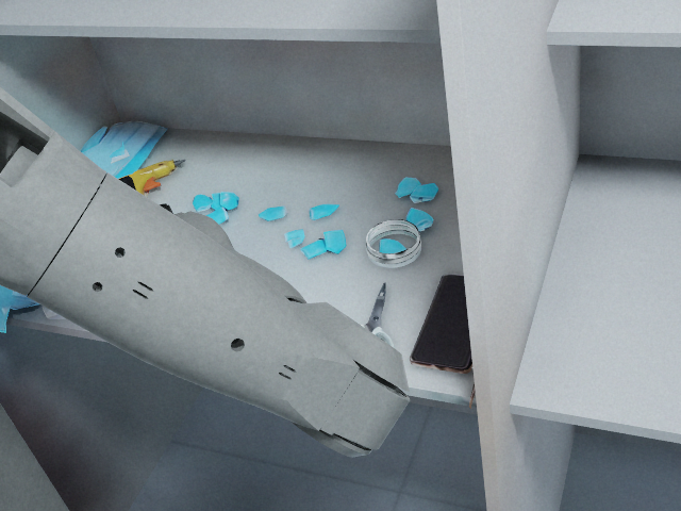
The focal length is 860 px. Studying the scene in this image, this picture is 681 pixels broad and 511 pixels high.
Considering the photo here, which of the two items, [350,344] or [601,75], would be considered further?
[601,75]

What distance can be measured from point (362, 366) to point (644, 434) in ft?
1.389

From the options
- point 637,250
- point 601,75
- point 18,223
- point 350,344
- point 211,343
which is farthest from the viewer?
point 601,75

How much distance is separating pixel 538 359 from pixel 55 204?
26.84 inches

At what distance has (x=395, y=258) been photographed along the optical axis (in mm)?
1256

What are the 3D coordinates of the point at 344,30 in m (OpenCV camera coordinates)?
(0.005, -0.288, 1.094)

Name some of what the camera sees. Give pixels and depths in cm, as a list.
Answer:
- yellow hot glue gun [145, 179]: 153.1 cm
- flat blue scrap [331, 237]: 132.9 cm
- face mask [98, 153]: 162.2 cm

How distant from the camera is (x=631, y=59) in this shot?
126.9cm

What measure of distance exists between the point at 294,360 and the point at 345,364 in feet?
0.163

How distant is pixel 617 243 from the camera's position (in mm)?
1228

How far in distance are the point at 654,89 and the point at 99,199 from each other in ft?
3.114

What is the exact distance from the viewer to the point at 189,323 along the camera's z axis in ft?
2.120

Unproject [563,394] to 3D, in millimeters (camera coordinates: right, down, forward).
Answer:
(271, 169, 1039)

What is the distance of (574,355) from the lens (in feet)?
3.555

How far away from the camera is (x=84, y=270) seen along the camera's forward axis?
62.0cm

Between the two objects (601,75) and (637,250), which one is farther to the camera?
(601,75)

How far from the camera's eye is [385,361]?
76.1 cm

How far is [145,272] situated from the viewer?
0.632 meters
